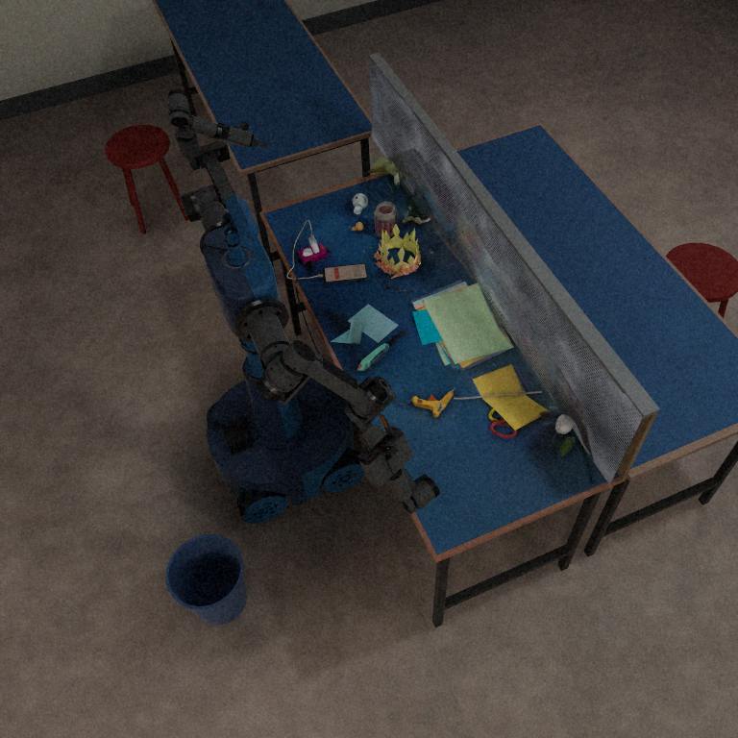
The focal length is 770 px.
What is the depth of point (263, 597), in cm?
290.1
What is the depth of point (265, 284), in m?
2.210
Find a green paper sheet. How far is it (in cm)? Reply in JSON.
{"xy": [476, 316], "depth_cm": 267.7}
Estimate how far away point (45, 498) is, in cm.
318.7
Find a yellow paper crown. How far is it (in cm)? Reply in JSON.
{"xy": [399, 270], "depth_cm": 280.5}
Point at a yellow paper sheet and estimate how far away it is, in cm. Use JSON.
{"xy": [517, 406], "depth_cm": 245.0}
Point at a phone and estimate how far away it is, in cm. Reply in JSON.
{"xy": [332, 272], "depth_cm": 283.5}
